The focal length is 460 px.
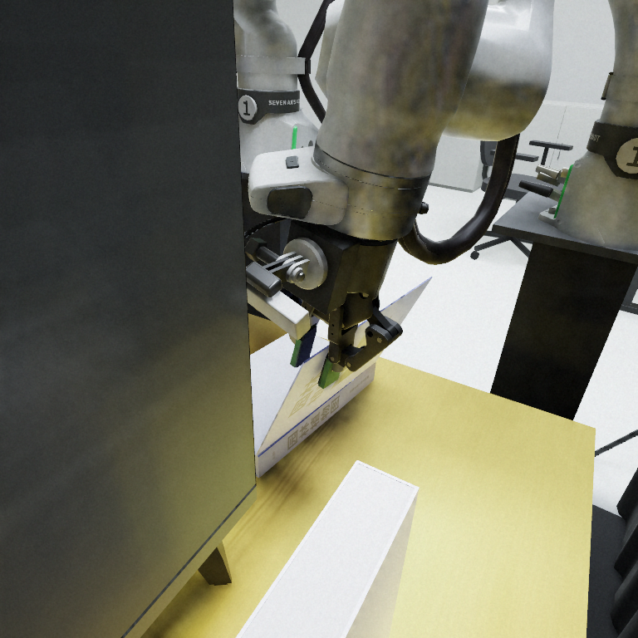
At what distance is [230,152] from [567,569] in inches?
19.42

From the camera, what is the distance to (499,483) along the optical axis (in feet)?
1.794

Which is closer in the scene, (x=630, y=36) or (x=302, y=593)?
(x=302, y=593)

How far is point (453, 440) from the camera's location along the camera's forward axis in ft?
1.983

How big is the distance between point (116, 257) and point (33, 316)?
0.131 ft

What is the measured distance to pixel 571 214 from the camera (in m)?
0.632

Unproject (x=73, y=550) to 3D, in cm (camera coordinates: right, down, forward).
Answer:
(-11.6, 10.9, 21.9)

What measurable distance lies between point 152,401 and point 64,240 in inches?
3.85

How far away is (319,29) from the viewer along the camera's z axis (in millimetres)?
806

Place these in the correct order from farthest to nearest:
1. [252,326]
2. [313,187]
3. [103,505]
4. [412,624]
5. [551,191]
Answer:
[252,326] > [551,191] > [412,624] > [313,187] > [103,505]

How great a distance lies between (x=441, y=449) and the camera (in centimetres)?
59.0

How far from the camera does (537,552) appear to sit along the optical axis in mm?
472

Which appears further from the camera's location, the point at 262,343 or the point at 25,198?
the point at 262,343

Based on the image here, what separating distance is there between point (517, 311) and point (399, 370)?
0.212m

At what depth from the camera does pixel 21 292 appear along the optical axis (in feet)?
0.534

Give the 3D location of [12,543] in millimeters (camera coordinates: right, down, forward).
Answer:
(-125, 91, 189)

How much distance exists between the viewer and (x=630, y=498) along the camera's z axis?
134.3 centimetres
